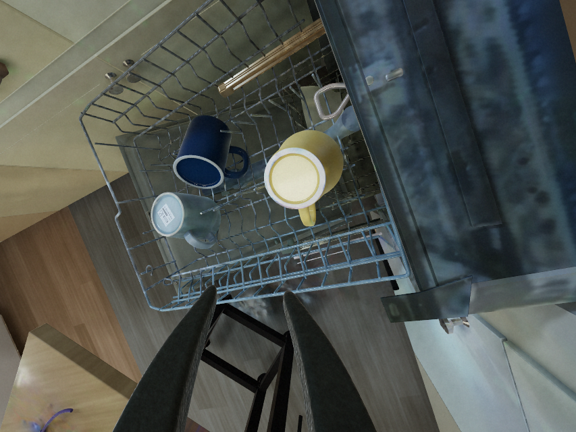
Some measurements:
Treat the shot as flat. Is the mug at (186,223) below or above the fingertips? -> above
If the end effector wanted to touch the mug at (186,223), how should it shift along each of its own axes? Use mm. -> 110 mm left, 49 mm down, 235 mm forward
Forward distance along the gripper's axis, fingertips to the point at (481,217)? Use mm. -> 20 mm
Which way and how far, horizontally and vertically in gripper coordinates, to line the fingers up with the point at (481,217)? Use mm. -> 151 mm right, 43 mm up
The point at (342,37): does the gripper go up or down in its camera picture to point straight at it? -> up
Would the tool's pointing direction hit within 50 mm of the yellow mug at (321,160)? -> no
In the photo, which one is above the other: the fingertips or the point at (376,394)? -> the fingertips
